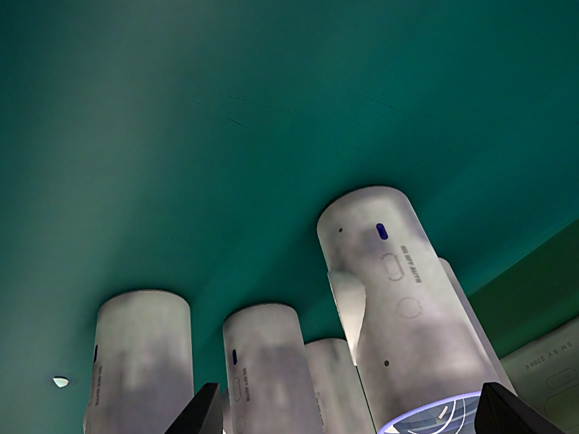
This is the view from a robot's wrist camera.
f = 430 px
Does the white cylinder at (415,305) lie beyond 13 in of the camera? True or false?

false

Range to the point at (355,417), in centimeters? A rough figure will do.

Its depth is about 28 cm.

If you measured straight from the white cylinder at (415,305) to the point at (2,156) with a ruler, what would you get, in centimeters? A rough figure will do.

Somewhere around 15 cm.

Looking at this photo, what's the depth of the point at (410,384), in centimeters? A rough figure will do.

14 cm, roughly.

